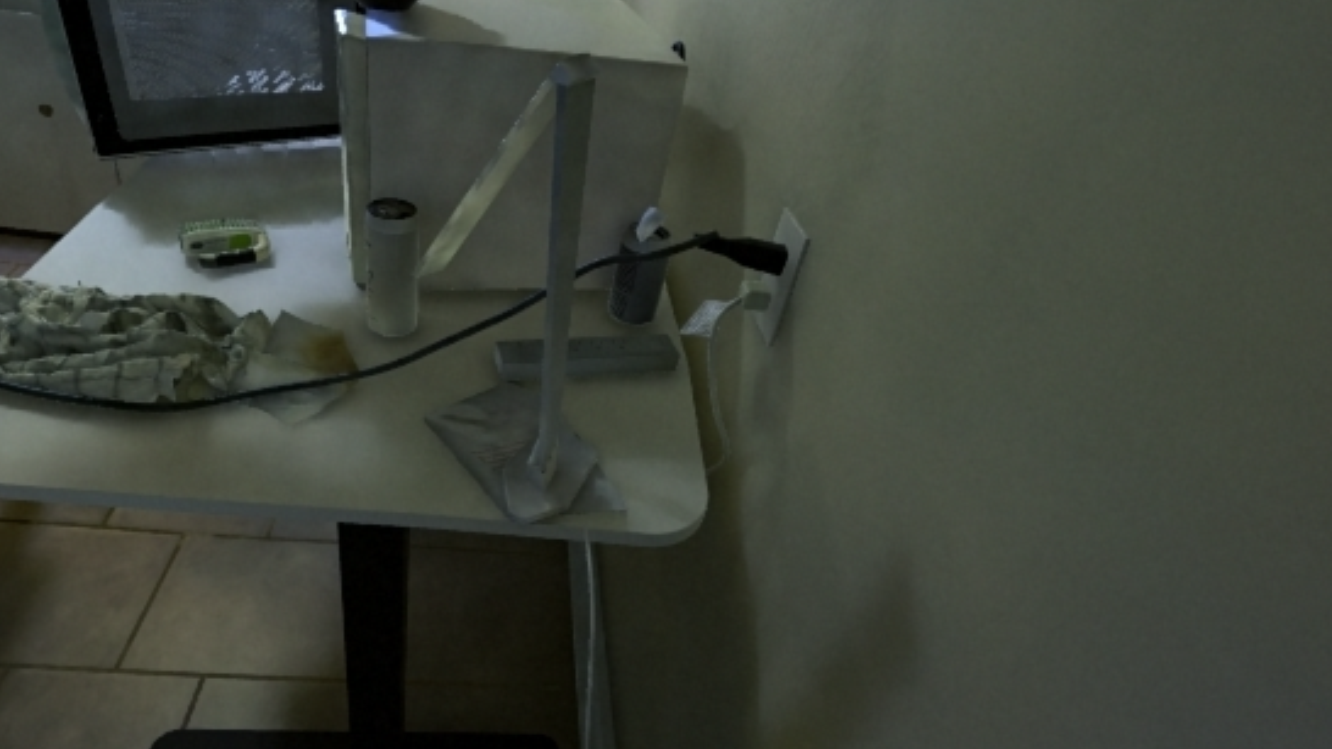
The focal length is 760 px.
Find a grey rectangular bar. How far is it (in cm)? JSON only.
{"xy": [659, 354], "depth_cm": 90.0}
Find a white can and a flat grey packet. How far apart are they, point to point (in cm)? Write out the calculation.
White can: at (391, 230), depth ≈ 80.5 cm
Flat grey packet: at (486, 430), depth ≈ 79.0 cm
Gap across the image ≈ 23.6 cm
Depth gap = 80.5 − 79.0 = 1.5 cm
Total distance = √(gap across the image² + depth gap²) = √(23.6² + 1.5²) = 23.6 cm
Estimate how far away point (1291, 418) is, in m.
0.268
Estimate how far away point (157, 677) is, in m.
1.311
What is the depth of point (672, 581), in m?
1.029
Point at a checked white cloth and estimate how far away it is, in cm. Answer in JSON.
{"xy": [54, 347], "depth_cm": 74.9}
